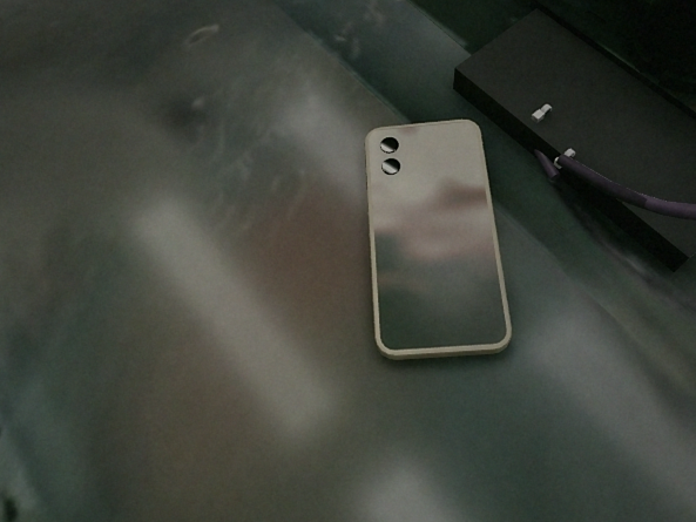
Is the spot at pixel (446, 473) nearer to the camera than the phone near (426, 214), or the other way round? That would be the spot at pixel (446, 473).
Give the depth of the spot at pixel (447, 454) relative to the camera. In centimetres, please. 29.4 cm or so.
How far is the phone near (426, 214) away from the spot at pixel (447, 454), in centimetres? Around 13.6 cm.
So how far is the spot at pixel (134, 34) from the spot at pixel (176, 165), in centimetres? About 13.4 cm, straight-line.
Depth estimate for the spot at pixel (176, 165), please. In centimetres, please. Close to 38.9 cm.
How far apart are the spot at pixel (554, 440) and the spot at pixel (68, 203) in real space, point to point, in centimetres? Around 33.5 cm, point to point.
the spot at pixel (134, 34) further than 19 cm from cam yes
